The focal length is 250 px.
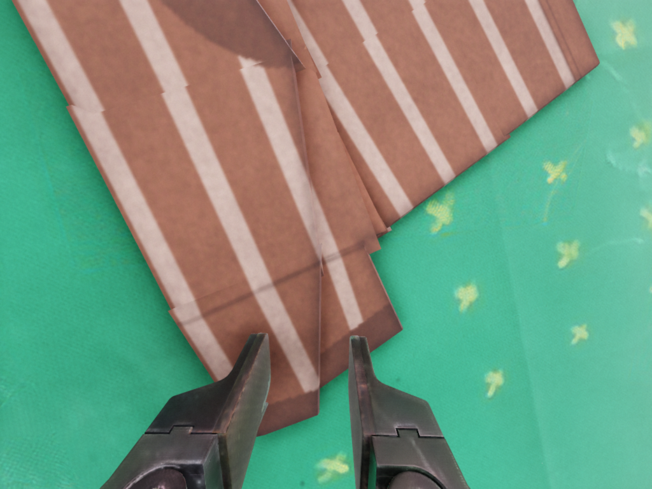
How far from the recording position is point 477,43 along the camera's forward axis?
0.11 metres

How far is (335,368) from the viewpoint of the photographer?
110mm

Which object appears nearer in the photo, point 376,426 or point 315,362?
point 376,426

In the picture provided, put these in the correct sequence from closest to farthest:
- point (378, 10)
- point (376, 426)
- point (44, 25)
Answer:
1. point (376, 426)
2. point (44, 25)
3. point (378, 10)

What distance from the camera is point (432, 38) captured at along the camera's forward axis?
0.358 feet

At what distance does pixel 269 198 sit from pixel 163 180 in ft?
0.11

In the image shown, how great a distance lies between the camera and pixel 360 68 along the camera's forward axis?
0.343ft

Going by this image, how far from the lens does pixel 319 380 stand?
0.11 meters

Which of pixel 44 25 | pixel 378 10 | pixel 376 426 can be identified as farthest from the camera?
pixel 378 10

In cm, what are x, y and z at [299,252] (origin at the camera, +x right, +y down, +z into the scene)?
(-1.0, 0.3, 9.2)

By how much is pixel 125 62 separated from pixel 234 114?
1.37 inches

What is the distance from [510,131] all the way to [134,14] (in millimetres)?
153

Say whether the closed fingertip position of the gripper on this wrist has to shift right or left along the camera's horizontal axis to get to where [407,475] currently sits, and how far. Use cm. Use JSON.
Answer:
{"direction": "right", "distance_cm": 2.0}

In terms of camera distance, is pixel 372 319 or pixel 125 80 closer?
pixel 125 80

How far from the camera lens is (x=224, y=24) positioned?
82mm

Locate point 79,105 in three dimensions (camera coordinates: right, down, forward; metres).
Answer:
(-0.076, -0.043, 0.078)

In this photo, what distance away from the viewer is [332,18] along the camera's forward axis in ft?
0.33

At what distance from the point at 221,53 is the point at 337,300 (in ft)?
0.32

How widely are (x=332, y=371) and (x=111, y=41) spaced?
140mm

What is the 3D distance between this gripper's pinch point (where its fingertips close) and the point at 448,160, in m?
0.10

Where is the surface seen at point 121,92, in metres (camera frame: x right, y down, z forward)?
(-0.063, -0.047, 0.079)

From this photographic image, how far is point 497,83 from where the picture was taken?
4.58 inches

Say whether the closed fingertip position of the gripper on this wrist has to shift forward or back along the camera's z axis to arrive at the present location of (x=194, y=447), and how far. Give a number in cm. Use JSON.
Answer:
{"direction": "back", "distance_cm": 4.2}

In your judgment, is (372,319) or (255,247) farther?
(372,319)

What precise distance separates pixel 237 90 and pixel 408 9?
8.3 centimetres

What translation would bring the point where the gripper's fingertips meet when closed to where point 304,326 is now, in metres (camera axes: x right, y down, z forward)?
(-0.002, -0.010, 0.007)

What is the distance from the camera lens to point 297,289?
0.305 ft
